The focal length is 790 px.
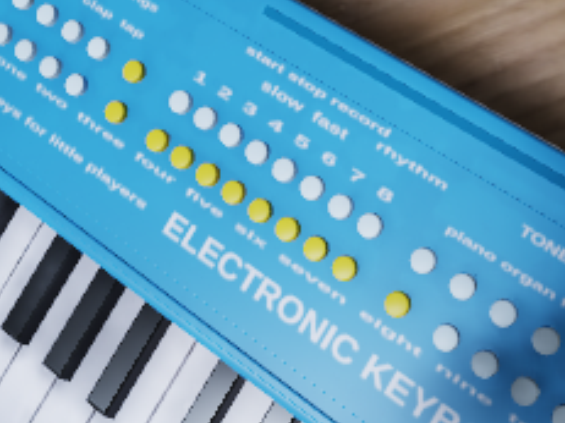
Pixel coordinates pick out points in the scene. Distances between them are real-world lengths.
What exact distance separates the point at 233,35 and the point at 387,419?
114 mm

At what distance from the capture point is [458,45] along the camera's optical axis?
0.249 metres

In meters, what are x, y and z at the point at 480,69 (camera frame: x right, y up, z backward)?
(0.064, 0.045, -0.246)

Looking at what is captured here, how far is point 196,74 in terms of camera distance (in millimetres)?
235

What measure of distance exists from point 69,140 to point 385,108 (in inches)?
3.89

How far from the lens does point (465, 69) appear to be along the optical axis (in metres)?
0.248

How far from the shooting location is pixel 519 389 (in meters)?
0.192

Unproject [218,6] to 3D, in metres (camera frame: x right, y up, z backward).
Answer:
(-0.018, 0.061, -0.234)

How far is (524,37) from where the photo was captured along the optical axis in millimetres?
240

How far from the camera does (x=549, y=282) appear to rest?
192mm

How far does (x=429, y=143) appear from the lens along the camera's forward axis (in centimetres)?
20.6

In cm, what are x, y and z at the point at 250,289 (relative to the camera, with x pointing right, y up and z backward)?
(-0.8, -2.1, -22.4)

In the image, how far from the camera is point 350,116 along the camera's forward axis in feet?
0.706

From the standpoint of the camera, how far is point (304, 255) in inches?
8.60
